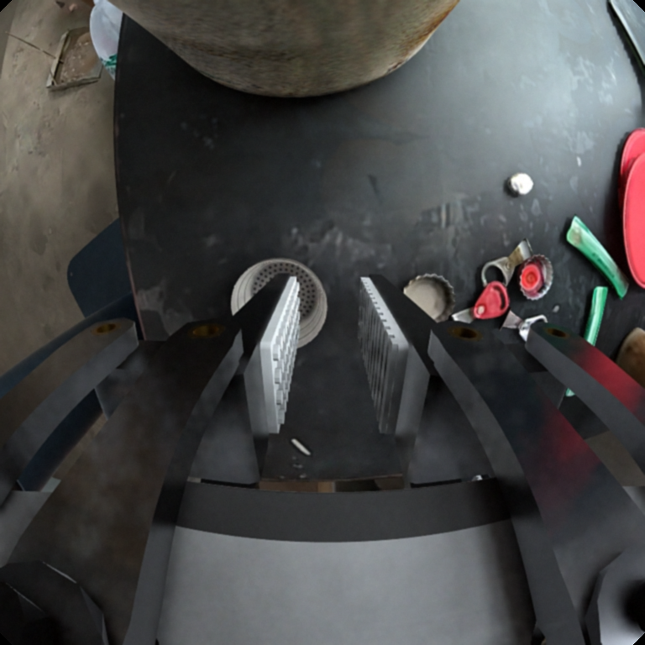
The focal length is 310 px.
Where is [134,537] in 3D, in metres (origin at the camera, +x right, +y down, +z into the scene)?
(-0.012, 0.014, 0.014)

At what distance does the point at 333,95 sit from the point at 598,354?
0.139 meters

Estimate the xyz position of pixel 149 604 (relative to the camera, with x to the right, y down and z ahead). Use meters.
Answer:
(-0.010, 0.017, 0.011)

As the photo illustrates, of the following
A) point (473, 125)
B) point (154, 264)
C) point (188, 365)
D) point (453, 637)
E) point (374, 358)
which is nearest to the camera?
point (453, 637)

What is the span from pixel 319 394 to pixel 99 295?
816 millimetres

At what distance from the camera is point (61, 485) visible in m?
0.016

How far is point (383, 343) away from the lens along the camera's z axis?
64 millimetres

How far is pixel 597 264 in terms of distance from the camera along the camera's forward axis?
0.134 metres

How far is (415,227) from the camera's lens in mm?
137

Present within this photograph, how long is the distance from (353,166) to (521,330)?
12.9 centimetres

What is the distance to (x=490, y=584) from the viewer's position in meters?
0.014

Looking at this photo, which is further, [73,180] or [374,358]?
[73,180]

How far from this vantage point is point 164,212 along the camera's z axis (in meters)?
0.133

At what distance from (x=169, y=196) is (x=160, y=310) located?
0.198 feet

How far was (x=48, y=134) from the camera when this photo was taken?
705 millimetres

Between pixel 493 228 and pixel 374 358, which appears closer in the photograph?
pixel 374 358

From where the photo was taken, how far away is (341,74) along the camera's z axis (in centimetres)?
8.8
